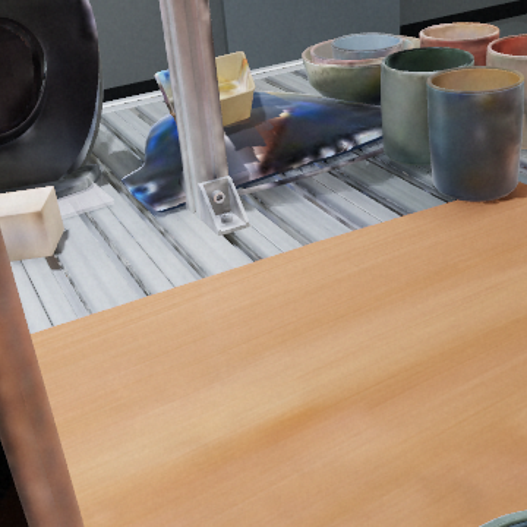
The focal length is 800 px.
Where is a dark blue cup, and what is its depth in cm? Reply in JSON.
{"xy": [480, 167], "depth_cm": 63.1}
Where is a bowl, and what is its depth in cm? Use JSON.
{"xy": [365, 85], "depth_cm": 82.4}
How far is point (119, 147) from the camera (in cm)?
85.6
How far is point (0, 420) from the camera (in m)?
0.193
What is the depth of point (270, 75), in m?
1.049
